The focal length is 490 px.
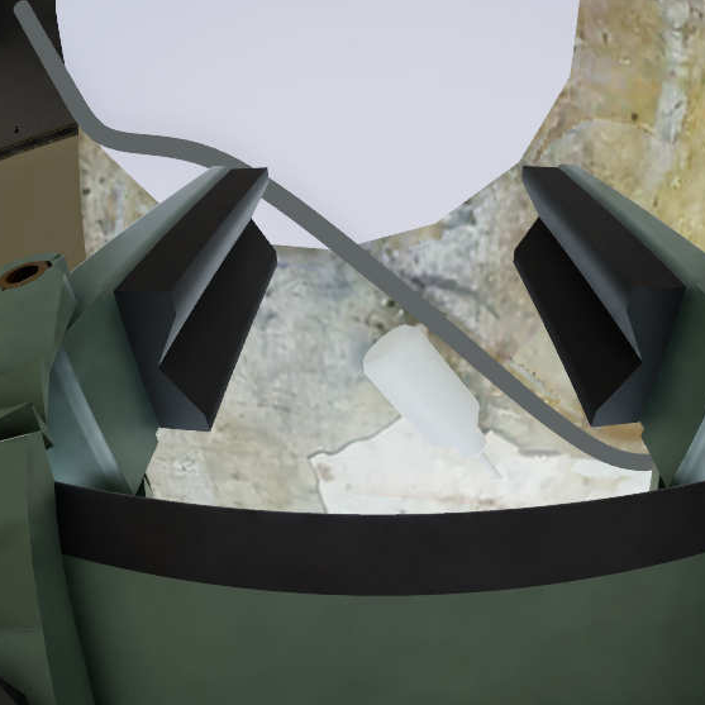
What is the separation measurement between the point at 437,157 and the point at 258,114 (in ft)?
0.227

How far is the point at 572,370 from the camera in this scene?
0.066m

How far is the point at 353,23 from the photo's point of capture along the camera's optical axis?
0.148 meters

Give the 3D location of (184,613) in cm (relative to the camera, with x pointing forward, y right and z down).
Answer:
(2.2, -0.8, 1.3)

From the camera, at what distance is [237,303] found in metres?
0.080

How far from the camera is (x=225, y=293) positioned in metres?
0.078

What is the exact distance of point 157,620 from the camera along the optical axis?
2.1 cm

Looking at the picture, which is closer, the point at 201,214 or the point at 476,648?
the point at 476,648

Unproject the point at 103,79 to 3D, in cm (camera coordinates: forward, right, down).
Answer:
(16.7, -10.9, -11.1)

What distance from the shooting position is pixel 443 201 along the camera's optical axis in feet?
0.562

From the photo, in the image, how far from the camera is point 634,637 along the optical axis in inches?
0.73

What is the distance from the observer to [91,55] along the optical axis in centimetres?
16.3

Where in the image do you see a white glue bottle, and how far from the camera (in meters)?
(403,368), 0.177 meters

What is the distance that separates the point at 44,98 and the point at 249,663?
2.389ft

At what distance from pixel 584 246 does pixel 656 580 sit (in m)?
0.050

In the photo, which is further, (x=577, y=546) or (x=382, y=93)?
(x=382, y=93)

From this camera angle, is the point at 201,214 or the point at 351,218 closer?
the point at 201,214
